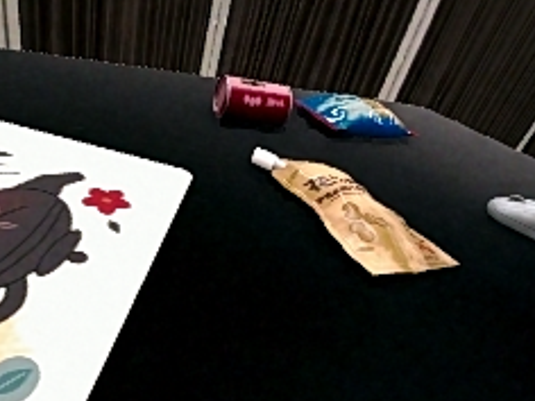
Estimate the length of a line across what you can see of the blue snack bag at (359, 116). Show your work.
True size ~ 18.9 cm
Opposite edges: (295, 100), (410, 129)
Size in pixels = sqrt((410 - 295)**2 + (129 - 100)**2) = 119 px
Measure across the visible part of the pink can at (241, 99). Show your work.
True size ~ 10.4 cm
Opposite edges: (213, 96), (291, 105)
Size in pixels = sqrt((291 - 213)**2 + (105 - 96)**2) = 79 px
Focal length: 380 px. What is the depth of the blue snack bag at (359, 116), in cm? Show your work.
Depth = focal length * true size / size in pixels = 380 * 18.9 / 119 = 60.4 cm
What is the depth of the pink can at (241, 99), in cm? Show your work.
Depth = focal length * true size / size in pixels = 380 * 10.4 / 79 = 50.0 cm
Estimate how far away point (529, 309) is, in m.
0.295
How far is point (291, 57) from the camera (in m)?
1.144
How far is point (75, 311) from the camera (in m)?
0.189
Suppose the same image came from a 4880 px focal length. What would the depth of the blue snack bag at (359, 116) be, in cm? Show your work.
Depth = focal length * true size / size in pixels = 4880 * 18.9 / 119 = 775.1 cm
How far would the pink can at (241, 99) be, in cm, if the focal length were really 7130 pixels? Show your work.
Depth = focal length * true size / size in pixels = 7130 * 10.4 / 79 = 938.6 cm
